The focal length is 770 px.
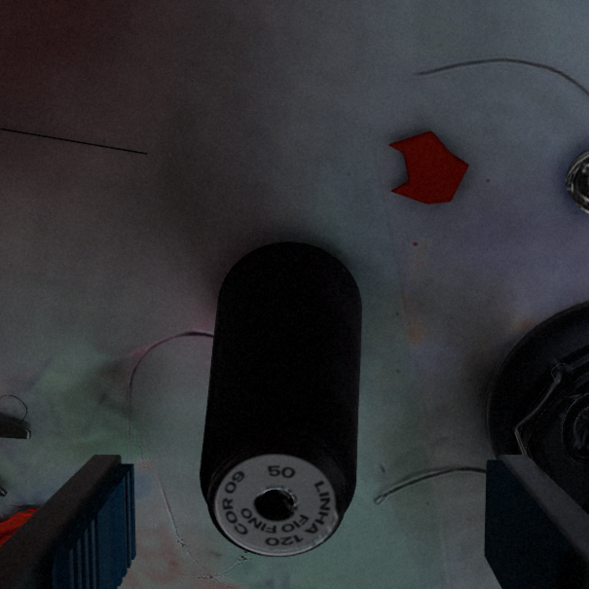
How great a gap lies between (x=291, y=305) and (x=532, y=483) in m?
0.10

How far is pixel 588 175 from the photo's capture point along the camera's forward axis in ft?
0.82

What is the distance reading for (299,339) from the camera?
0.21 metres

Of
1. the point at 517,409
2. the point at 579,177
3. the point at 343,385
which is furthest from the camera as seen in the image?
the point at 517,409

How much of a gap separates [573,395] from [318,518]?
11.2 cm

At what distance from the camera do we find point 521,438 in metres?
0.26

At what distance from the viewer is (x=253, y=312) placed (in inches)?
8.79

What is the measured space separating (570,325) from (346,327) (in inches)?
3.56

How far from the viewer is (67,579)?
118 millimetres

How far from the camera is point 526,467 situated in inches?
6.03

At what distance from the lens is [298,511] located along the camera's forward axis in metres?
0.18

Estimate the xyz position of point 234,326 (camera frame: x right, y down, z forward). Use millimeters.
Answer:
(-17, 9, 223)

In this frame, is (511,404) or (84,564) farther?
(511,404)

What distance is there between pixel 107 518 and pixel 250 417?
0.04 m

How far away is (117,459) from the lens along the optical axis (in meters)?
0.16

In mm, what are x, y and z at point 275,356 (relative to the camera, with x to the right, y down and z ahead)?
(-5, 16, 198)

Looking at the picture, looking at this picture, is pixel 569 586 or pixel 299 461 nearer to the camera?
pixel 569 586
